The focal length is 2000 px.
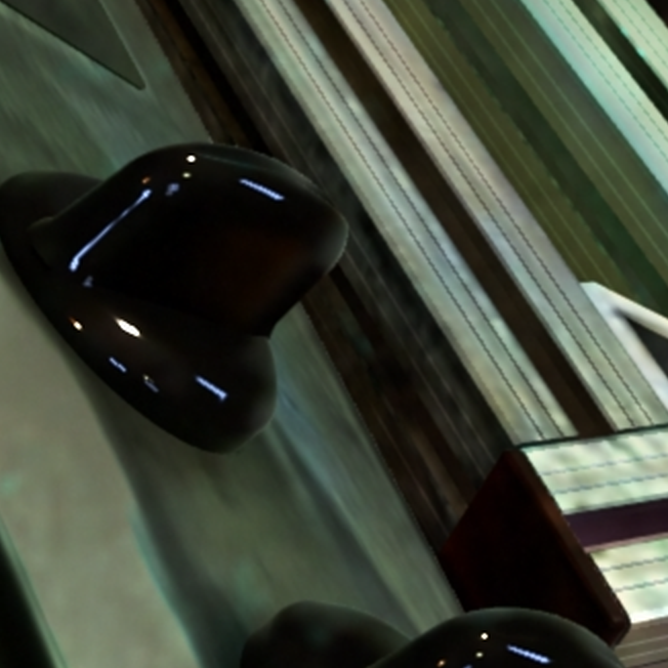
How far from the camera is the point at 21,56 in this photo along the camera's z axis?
0.306 meters

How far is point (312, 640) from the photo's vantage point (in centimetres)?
21.8

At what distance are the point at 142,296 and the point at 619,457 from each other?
12.8 centimetres

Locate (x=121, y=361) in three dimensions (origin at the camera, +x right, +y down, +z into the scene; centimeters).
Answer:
(-2.6, 0.3, 24.2)

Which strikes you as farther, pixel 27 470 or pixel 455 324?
pixel 455 324

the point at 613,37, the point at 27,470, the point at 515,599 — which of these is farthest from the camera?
the point at 613,37

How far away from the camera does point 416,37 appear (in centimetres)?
48.5

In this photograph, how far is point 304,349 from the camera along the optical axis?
0.318 meters

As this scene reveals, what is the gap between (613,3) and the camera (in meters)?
0.465

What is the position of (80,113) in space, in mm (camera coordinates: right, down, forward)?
(-39, -34, 310)

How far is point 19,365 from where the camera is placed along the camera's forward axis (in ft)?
0.743

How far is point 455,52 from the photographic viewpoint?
0.472 meters

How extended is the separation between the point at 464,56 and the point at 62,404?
0.260 m

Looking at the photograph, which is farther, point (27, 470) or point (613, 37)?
point (613, 37)

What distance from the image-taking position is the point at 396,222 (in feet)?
1.233

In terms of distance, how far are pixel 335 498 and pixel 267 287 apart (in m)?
0.036

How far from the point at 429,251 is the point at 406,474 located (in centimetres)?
4.2

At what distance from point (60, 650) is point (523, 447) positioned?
168 millimetres

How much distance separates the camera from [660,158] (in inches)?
16.72

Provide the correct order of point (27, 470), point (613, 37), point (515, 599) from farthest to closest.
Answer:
1. point (613, 37)
2. point (515, 599)
3. point (27, 470)

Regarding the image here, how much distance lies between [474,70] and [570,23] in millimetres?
27

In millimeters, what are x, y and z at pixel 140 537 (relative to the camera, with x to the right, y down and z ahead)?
(-21, 23, 221)
